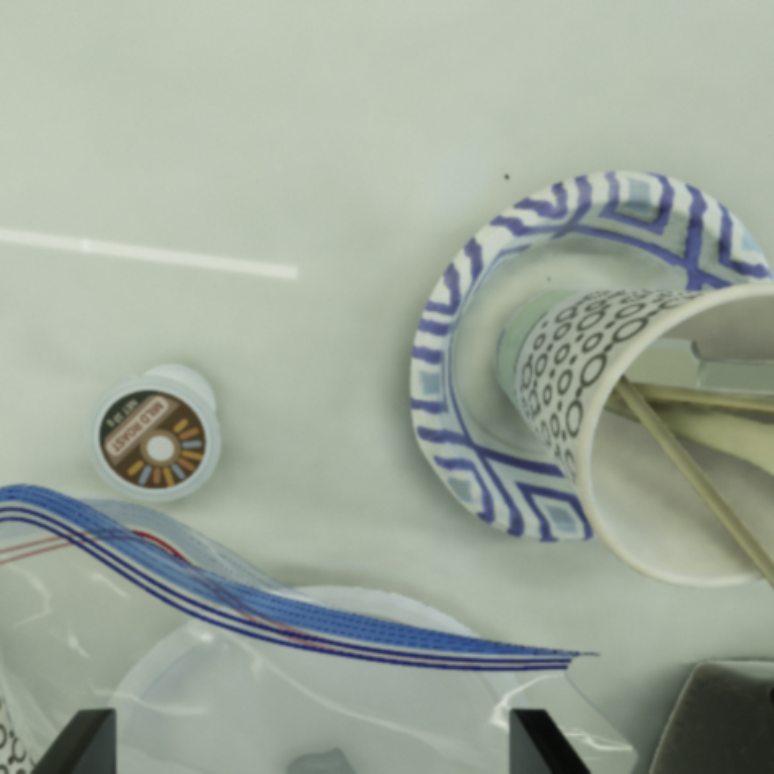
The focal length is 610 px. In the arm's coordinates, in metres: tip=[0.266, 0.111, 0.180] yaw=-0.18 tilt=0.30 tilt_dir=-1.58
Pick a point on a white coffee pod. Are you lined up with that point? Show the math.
White coffee pod: pixel (131, 421)
Spot straight below the gripper: (297, 453)
Gap right in the image ≈ -0.062 m
Gap up in the image ≈ 0.033 m
Image right, in the arm's axes = (cos(yaw), sin(yaw)) = (cos(-0.18), sin(-0.18)) = (0.984, -0.179)
Image up, in the arm's axes = (-sin(yaw), cos(yaw)) = (0.179, 0.984)
Move = gap right * image right + gap up * image up = -0.062 * (0.984, -0.179) + 0.033 * (0.179, 0.984) = (-0.055, 0.044) m
New position = tip + move = (0.266, 0.111) + (-0.055, 0.044) = (0.211, 0.155) m
Length of the move = sqrt((-0.055)^2 + 0.044^2) = 0.070 m
Lined up (within 0.02 m)? 0.070 >= 0.02, so no
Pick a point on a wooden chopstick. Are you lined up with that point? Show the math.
Wooden chopstick: pixel (736, 526)
Spot straight below the gripper: (297, 453)
Gap right in the image ≈ 0.129 m
Gap up in the image ≈ 0.019 m, after correcting for the viewing angle (in raw pixels, the point is below the landing spot)
Image right, in the arm's axes = (cos(yaw), sin(yaw)) = (cos(-0.18), sin(-0.18)) = (0.984, -0.179)
Image up, in the arm's axes = (-sin(yaw), cos(yaw)) = (0.179, 0.984)
Move = gap right * image right + gap up * image up = 0.129 * (0.984, -0.179) + 0.019 * (0.179, 0.984) = (0.130, -0.004) m
New position = tip + move = (0.266, 0.111) + (0.130, -0.004) = (0.396, 0.107) m
Length of the move = sqrt(0.130^2 + (-0.004)^2) = 0.130 m
Lined up (within 0.02 m)? 0.130 >= 0.02, so no
